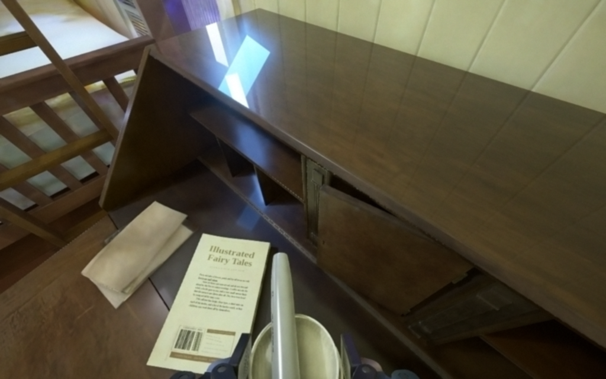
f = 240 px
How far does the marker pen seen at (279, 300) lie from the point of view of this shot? That's 16.4 cm.
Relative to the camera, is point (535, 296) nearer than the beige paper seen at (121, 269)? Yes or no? yes
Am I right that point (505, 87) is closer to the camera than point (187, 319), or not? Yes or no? yes
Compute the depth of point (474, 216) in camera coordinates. Looks like 19.3 cm.
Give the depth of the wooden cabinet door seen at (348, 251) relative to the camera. That's 31.3 cm.
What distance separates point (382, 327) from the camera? Depth: 36.8 cm.
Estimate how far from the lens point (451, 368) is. It's about 33.2 cm away.
